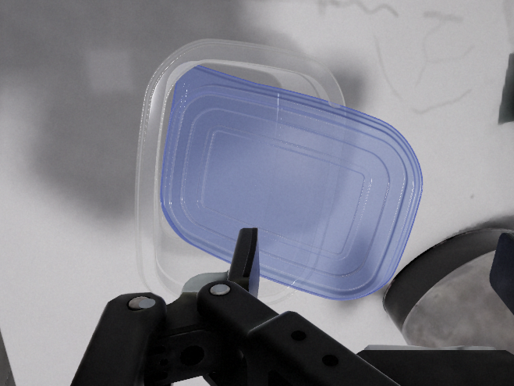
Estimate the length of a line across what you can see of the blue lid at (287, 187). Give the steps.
Actual span ≈ 16.0 cm
Endpoints: (163, 147), (412, 227)
Apparent span = √((412 - 163)² + (227 - 147)²) = 262 px
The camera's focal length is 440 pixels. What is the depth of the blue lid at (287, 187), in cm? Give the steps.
Depth = focal length × actual span / apparent span = 440 × 16.0 / 262 = 26.9 cm
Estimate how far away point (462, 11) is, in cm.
32.9
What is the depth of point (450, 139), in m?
0.372
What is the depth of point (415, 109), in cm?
34.7
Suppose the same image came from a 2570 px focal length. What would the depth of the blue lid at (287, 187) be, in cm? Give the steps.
Depth = focal length × actual span / apparent span = 2570 × 16.0 / 262 = 156.9 cm
